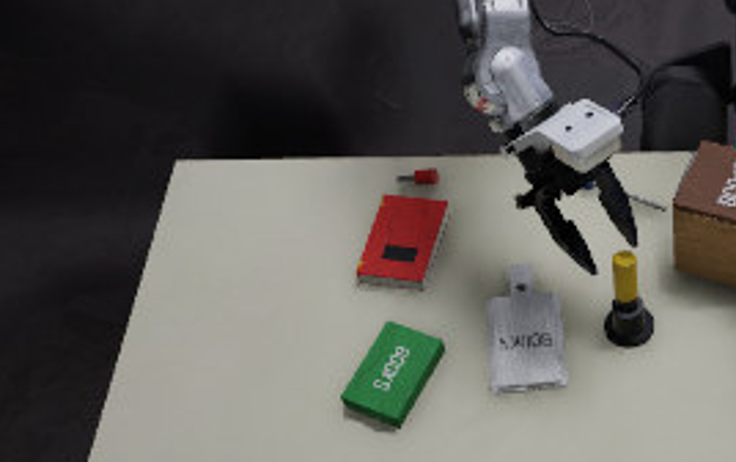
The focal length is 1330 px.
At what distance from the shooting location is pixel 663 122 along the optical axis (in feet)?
4.779

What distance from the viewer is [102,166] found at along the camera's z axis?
2.534m

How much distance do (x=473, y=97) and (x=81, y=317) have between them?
1.381 m

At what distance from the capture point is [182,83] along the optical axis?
263.0 centimetres

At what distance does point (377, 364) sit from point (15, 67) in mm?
1794

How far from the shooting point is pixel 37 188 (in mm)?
2533

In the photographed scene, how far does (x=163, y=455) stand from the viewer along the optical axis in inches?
46.91

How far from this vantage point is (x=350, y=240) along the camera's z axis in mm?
1299

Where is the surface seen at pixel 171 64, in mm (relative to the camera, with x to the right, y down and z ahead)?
(-388, -328, 2670)

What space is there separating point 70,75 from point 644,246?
1.743 metres

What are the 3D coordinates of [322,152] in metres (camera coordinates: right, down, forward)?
(-0.082, -0.142, 2.443)

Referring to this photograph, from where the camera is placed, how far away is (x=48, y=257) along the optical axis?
2421mm

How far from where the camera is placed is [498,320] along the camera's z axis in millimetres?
1196
